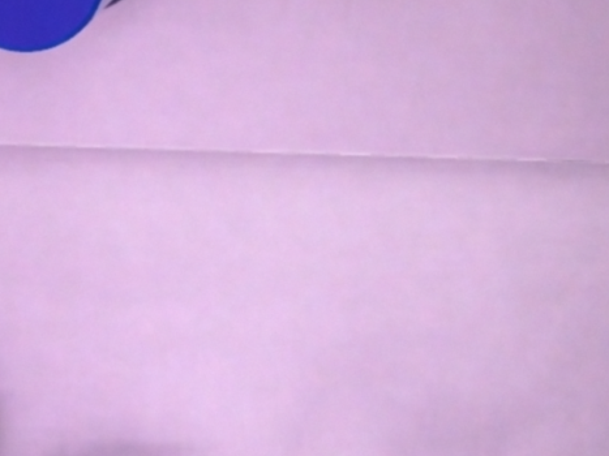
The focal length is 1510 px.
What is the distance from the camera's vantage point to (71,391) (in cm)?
20.4

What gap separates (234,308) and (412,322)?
24 millimetres

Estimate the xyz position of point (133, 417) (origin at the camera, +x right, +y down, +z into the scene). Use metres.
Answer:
(-0.023, 0.026, 0.205)

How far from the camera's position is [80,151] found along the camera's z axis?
0.642 ft

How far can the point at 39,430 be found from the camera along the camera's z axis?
206 mm

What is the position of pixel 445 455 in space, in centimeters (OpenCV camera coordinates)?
(1.9, 3.1, 20.7)

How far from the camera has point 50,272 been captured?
20.0 centimetres

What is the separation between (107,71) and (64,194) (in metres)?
0.024

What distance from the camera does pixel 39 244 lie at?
199 millimetres

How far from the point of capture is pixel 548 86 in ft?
0.592

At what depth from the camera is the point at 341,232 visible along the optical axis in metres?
0.199

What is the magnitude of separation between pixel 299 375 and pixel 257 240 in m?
0.020

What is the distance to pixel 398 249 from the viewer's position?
20.0 centimetres

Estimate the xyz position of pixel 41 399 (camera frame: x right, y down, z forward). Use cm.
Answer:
(-3.6, 2.3, 20.5)

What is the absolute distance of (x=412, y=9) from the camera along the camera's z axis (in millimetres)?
178

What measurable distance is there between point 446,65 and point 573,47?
0.015m
